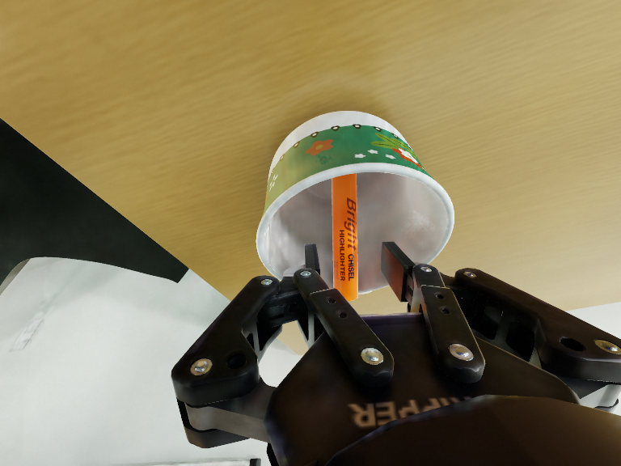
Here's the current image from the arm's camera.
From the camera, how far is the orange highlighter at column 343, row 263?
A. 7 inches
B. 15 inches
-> A.
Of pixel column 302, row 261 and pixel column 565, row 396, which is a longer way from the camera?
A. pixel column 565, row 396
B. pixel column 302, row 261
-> B.
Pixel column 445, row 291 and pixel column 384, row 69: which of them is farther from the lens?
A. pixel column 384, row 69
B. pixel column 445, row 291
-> A.
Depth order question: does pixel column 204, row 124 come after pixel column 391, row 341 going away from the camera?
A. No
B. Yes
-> B.
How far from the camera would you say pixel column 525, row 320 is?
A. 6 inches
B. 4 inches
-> B.
